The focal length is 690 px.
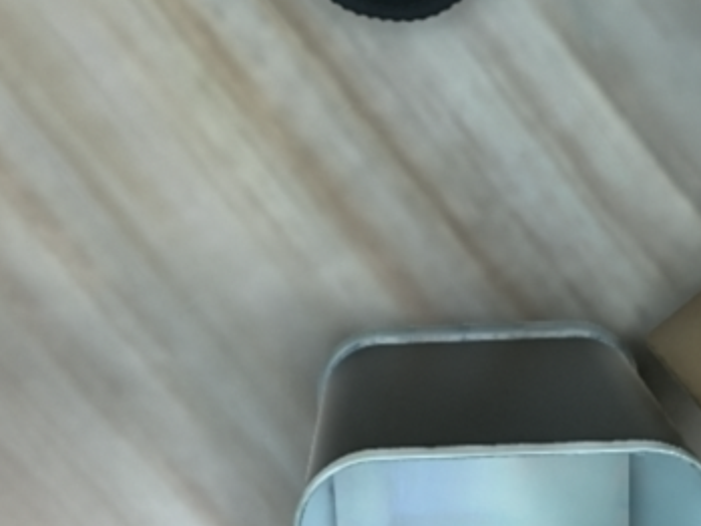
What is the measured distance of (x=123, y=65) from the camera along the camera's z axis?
5.08 inches

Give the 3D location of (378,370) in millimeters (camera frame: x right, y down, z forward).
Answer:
(5, 18, 126)

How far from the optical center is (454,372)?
124mm

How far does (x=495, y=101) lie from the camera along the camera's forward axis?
127 mm

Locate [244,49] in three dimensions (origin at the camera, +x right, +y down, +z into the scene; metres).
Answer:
(-0.020, -0.041, 0.127)

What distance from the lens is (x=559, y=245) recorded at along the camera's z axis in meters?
0.135

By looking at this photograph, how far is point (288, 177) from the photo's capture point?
0.440 ft

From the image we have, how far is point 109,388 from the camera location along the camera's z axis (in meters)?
0.151

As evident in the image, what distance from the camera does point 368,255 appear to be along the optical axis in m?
0.138

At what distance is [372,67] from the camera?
0.414ft

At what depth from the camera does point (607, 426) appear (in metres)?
0.105
